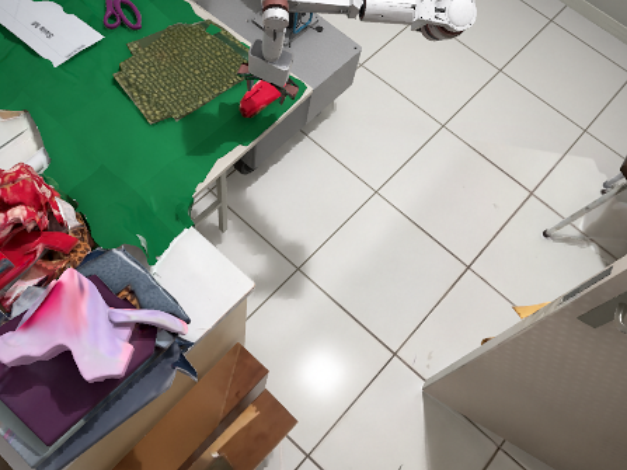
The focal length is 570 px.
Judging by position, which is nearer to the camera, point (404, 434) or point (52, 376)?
point (52, 376)

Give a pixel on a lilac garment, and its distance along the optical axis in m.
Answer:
[68, 324], 0.865 m

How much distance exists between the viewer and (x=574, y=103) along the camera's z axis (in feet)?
8.622

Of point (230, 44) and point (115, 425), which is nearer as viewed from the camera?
point (115, 425)

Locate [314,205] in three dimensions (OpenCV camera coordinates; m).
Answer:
(0.005, -0.115, 2.239)

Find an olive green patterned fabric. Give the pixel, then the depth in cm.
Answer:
(167, 79), 136.4 cm

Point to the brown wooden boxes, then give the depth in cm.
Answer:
(212,469), 135.0 cm

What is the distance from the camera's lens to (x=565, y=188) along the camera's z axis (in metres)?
2.419

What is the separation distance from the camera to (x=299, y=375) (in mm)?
1950

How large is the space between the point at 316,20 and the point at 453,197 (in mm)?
872

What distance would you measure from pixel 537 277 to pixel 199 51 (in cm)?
153.1

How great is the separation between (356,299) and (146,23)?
116.4 centimetres

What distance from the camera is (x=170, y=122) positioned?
4.341ft

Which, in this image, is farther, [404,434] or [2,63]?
[404,434]

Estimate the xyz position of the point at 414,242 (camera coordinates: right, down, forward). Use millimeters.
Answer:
(390, 27, 2224)

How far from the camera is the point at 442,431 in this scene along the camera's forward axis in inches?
75.97

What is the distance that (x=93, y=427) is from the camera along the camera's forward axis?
99.4 cm

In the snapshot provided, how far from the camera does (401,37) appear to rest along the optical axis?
2.675 metres

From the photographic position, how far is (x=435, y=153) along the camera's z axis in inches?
95.09

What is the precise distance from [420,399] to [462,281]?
0.482 m
